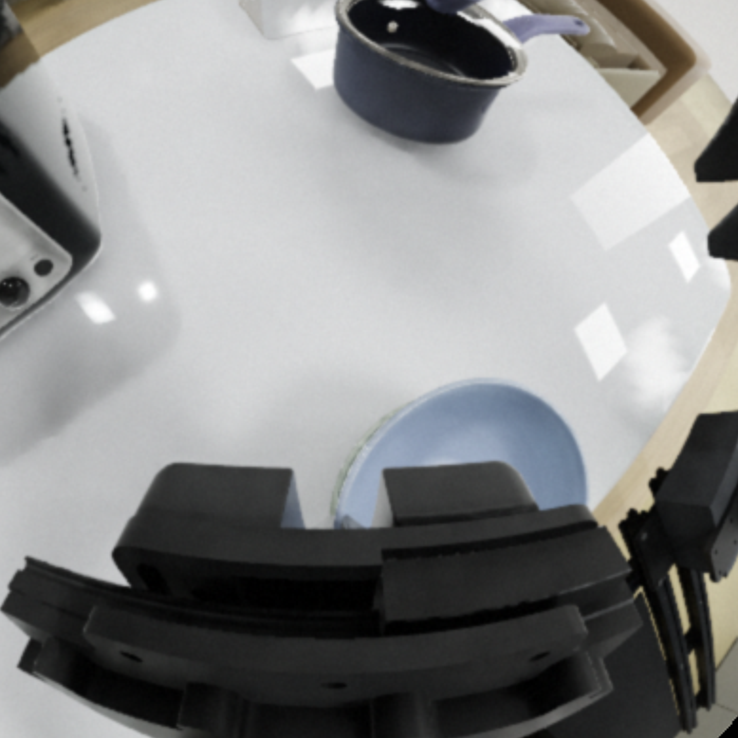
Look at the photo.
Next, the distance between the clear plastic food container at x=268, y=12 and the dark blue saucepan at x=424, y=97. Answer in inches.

8.0 in.

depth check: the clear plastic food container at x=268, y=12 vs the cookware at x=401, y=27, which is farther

The clear plastic food container.

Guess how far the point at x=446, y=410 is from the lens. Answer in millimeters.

194 mm.

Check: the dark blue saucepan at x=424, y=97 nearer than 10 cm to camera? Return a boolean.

False

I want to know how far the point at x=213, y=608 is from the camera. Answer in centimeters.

3.4 cm.

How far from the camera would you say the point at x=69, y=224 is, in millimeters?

168 mm.

